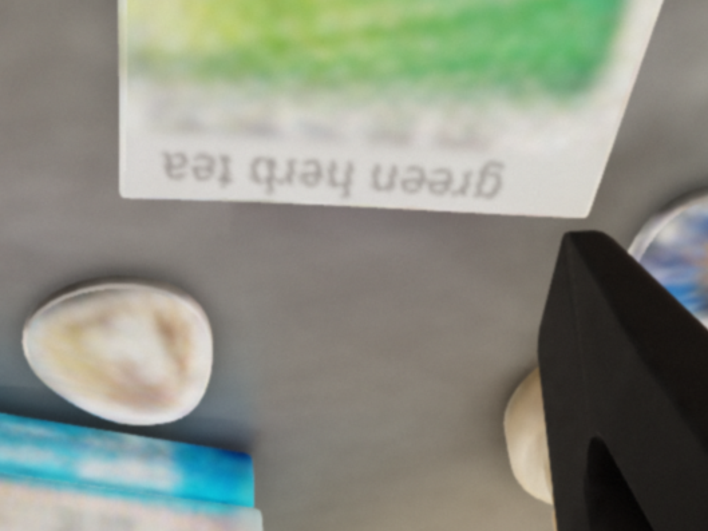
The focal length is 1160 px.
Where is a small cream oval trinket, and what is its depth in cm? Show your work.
Location: (133, 341)
Opposite edges: (24, 350), (212, 350)
Apparent size = 212 - 24 = 188 px
True size ~ 5.6 cm
Depth = focal length * true size / apparent size = 1160 * 5.6 / 188 = 34.6 cm
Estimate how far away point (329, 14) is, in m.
0.180
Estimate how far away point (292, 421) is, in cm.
37.3
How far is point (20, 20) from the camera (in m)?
0.269
